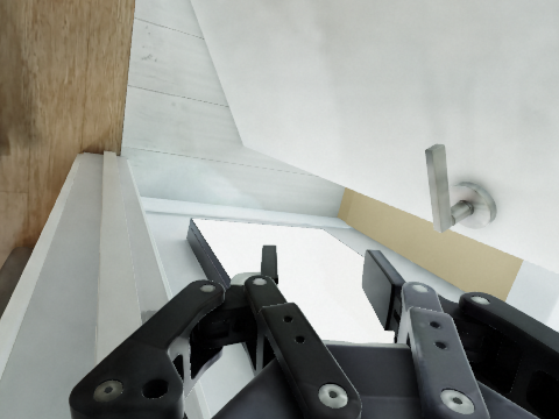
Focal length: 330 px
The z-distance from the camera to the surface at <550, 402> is 10 cm.
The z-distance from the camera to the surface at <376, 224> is 139 cm.
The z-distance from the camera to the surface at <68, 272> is 36 cm.
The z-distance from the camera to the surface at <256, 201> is 140 cm.
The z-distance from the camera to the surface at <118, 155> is 110 cm.
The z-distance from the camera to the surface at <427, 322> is 10 cm.
